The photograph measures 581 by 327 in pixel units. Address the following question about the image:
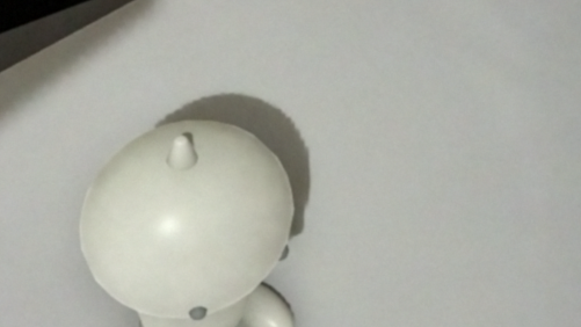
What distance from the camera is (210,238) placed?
1.498 ft

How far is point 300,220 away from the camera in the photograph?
52.6 centimetres

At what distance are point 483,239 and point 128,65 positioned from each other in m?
0.108

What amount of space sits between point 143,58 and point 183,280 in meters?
0.114

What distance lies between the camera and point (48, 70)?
0.555m

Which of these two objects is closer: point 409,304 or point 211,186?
point 211,186

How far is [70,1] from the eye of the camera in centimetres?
31.7

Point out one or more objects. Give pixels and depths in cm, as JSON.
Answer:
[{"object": "white figurine", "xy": [186, 215], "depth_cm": 45.5}]

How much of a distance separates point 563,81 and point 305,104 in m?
0.069

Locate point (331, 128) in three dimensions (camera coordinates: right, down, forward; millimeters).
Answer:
(11, -9, 544)

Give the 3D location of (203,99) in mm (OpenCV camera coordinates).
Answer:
(-23, -17, 549)

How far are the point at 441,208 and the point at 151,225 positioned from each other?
0.332 ft

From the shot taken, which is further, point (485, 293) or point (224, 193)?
point (485, 293)

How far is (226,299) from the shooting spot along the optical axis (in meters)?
0.469

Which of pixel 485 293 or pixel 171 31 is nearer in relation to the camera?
pixel 485 293

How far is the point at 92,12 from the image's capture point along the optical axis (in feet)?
1.995

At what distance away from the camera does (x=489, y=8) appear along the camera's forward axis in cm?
56.9

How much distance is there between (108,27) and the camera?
564 mm
